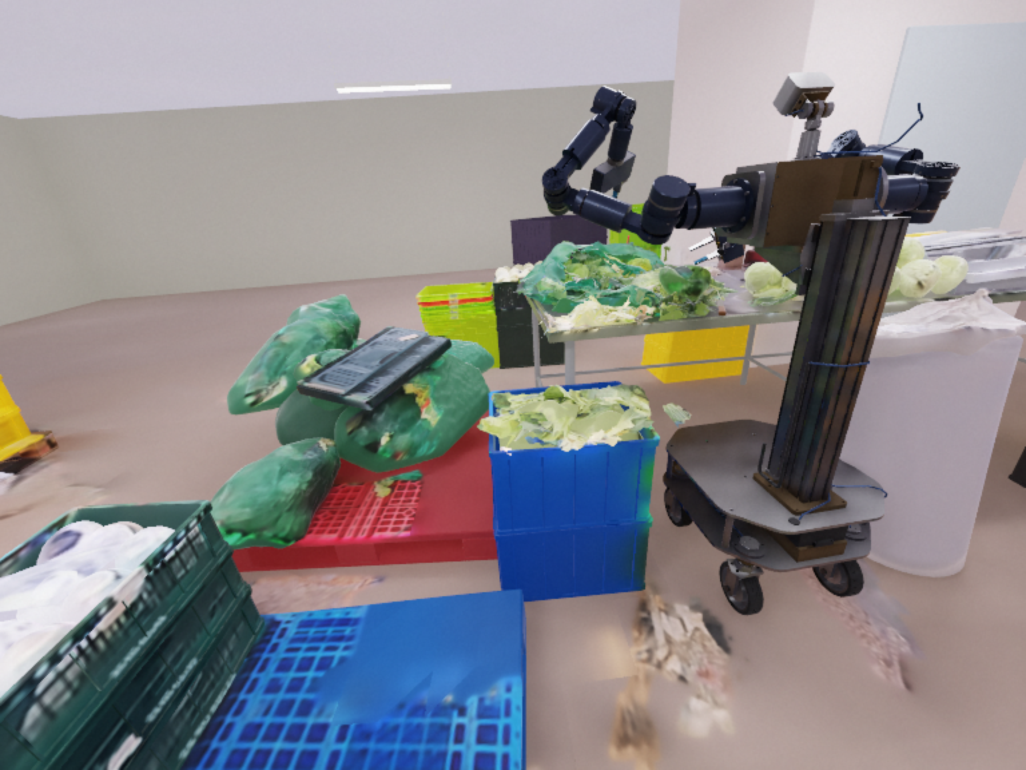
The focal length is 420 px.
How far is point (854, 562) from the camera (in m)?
1.324
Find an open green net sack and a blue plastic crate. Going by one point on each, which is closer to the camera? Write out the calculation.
Open green net sack: at (593, 257), depth: about 206.1 cm
Blue plastic crate: at (589, 489), depth: about 128.3 cm
Depths: 128.3 < 206.1
Closer: blue plastic crate
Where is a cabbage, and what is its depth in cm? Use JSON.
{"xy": [764, 278], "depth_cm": 167.3}
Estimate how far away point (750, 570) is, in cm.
128.3
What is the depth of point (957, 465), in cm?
129.4
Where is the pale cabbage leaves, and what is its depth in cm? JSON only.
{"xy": [592, 309], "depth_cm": 157.8}
